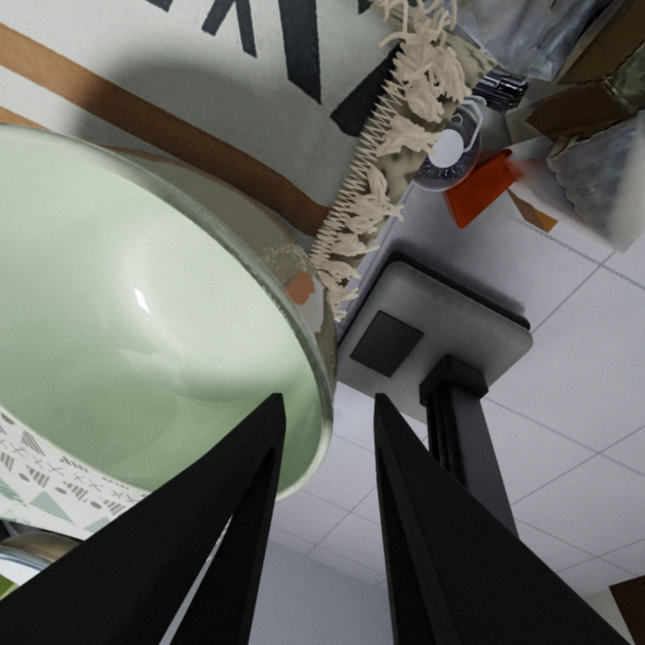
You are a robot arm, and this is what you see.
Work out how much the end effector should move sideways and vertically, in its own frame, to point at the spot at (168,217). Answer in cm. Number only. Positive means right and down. [-8, -5]
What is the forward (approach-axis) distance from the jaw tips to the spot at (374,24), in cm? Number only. 7
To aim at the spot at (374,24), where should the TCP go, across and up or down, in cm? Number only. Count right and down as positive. [+2, -11]
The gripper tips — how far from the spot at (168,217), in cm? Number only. 11
